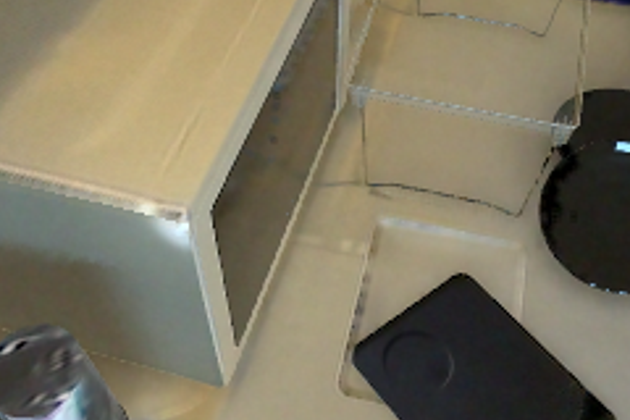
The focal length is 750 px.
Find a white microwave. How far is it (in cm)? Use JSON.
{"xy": [203, 74], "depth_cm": 52.9}
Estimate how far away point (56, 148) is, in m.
0.487
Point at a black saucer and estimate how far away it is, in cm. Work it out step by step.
Pixel: (628, 234)
Edge pixels: (622, 141), (622, 293)
Apparent size = 293 - 141 = 152 px
True size ~ 15.1 cm
Distance = focal length * true size / apparent size = 750 * 15.1 / 152 = 74.5 cm
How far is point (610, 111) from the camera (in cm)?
83.6
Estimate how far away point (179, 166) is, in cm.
47.7
